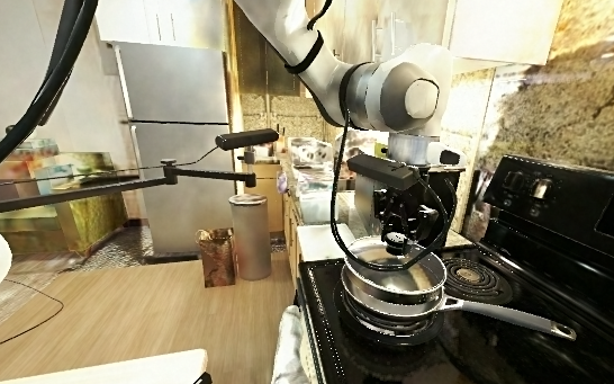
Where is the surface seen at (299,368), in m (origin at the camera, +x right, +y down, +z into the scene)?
(-0.009, 0.319, 0.451)

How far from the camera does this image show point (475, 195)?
0.880 meters

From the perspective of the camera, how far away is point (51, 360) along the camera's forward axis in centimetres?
144.1

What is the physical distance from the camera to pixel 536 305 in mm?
507

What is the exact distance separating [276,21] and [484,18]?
58.5cm

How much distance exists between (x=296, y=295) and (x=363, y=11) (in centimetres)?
109.9

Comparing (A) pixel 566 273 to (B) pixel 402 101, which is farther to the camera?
(A) pixel 566 273

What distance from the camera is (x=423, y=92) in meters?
0.325

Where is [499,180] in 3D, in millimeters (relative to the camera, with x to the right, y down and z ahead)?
(555, -32, 670)

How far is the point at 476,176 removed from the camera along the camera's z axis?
87.2 cm

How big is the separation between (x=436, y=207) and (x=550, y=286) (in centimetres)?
31.8

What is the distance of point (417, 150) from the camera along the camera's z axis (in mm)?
394

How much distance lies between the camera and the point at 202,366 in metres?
0.556

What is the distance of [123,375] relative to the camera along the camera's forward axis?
1.783ft

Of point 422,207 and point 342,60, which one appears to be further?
point 342,60

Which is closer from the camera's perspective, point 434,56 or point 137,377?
point 434,56

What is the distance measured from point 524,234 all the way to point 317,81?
0.690 metres
